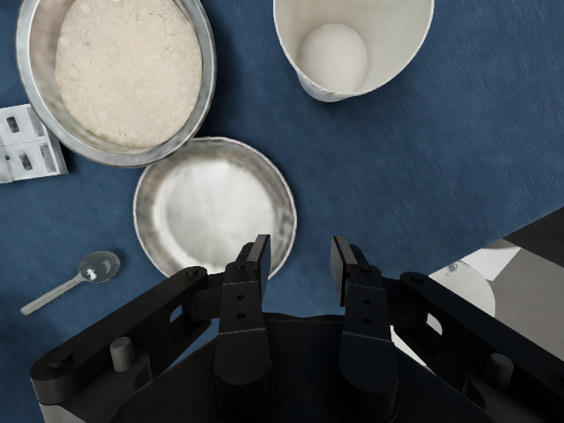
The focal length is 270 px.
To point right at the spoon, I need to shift 193 millimeters to the left and 58 millimeters down.
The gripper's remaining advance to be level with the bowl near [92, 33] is 67 millimeters.
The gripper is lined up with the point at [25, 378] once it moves 298 millimeters to the left and 194 millimeters down.
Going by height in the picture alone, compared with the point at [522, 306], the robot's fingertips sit higher.
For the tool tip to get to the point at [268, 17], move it 26 millimeters to the left, 148 millimeters up and 91 millimeters forward.
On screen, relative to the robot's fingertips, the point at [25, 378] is lower.
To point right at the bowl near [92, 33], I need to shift 147 millimeters to the left and 132 millimeters up.
